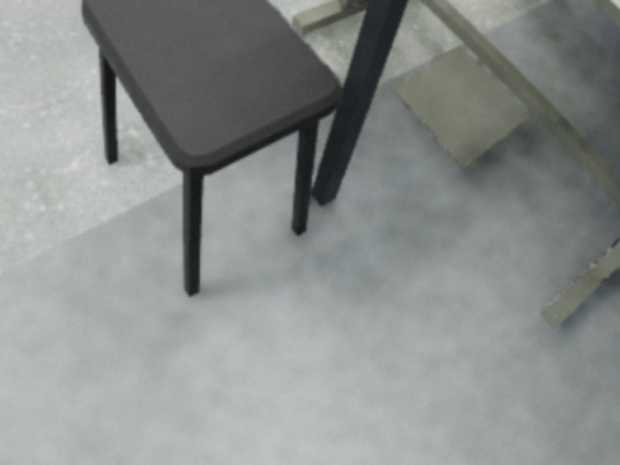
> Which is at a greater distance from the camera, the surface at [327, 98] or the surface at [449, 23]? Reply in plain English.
My answer is the surface at [449, 23].
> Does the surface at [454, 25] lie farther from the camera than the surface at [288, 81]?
yes
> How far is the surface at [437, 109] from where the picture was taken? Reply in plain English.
Depth: 1.53m.
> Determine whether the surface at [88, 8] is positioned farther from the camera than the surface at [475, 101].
no
